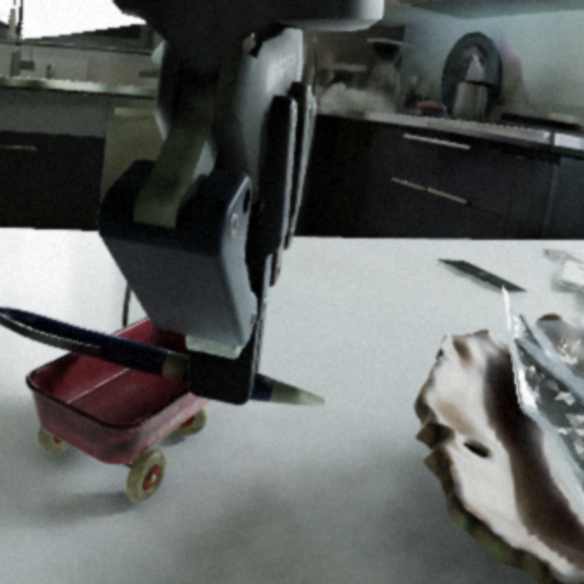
For the long grey plastic packaging at column 557, row 355 and the blue pen at column 138, row 353, which is farther from the camera? The long grey plastic packaging.
Less than 7 centimetres between the lens and point column 108, row 212? No.
At what distance from the camera does point column 451, row 487 appear? [cm] 15.8 centimetres.
Next, the distance between point column 155, row 218 and the blue pen at column 138, row 353. [cm] 10.7 centimetres.
If I drew a straight line from the long grey plastic packaging at column 557, row 355 to point column 108, row 212, how long would it be? [cm] 24.0 centimetres.
Point column 482, row 112 or point column 209, row 98: which one is nearer the camera? Point column 209, row 98.
